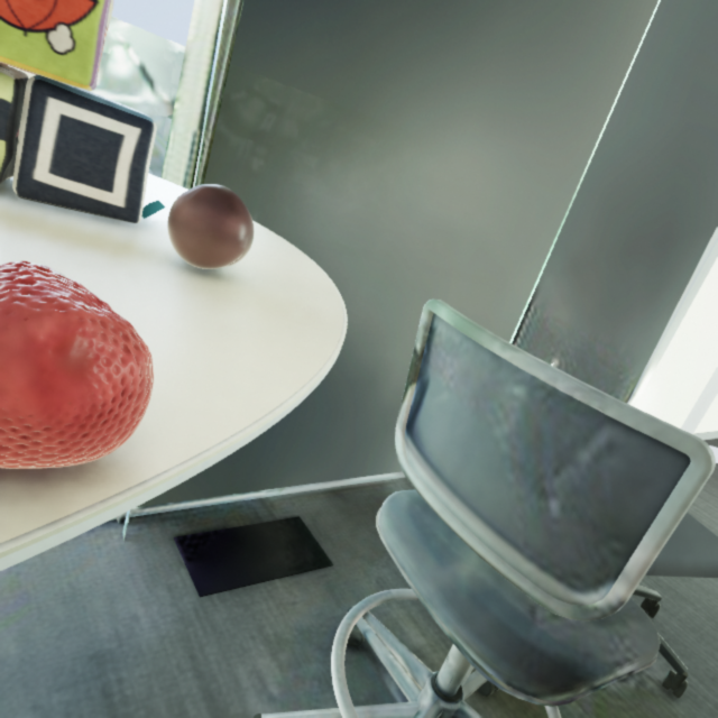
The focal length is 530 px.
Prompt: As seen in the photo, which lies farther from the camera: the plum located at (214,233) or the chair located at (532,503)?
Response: The chair

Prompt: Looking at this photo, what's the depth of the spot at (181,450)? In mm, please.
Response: 154 mm

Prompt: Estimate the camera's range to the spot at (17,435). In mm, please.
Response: 105 mm

